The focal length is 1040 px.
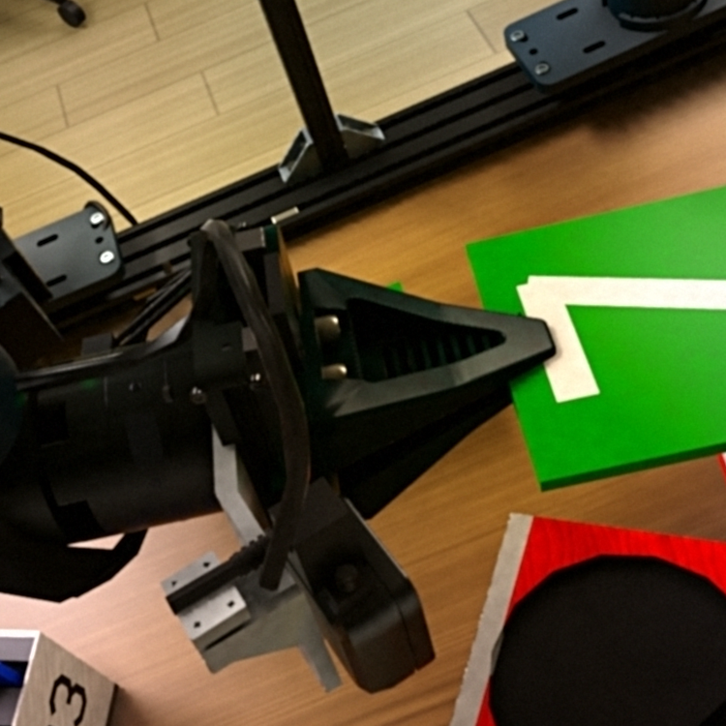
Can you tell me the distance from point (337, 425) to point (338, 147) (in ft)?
1.52

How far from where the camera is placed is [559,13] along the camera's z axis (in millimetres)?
720

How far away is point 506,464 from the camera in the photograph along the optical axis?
59.5cm

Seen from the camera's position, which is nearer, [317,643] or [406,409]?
[317,643]

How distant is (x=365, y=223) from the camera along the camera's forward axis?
0.72m

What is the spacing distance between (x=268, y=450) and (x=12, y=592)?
8.5 cm

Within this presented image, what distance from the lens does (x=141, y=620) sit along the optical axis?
59.4cm

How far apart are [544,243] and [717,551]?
161mm

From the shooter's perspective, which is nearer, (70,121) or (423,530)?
(423,530)

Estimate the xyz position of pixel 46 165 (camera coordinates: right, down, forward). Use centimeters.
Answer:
(-60.5, -37.9, 199.3)

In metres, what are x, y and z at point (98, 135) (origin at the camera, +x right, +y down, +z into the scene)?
(-0.510, -0.439, 2.007)

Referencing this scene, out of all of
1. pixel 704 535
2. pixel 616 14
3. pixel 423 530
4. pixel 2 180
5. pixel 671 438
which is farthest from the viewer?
pixel 2 180

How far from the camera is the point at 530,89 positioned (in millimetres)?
727

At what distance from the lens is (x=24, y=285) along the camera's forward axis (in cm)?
37.5

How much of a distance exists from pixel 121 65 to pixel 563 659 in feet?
6.31

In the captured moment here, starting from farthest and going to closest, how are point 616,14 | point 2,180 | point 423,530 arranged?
1. point 2,180
2. point 616,14
3. point 423,530

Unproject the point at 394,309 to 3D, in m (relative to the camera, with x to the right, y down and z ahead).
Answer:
(0.010, -0.017, 0.322)

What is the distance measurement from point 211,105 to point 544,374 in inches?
69.77

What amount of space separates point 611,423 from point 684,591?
16.1 cm

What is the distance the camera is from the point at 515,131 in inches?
28.18

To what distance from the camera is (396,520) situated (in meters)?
0.59

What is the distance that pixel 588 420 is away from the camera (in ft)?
0.97

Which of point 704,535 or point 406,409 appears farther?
point 704,535
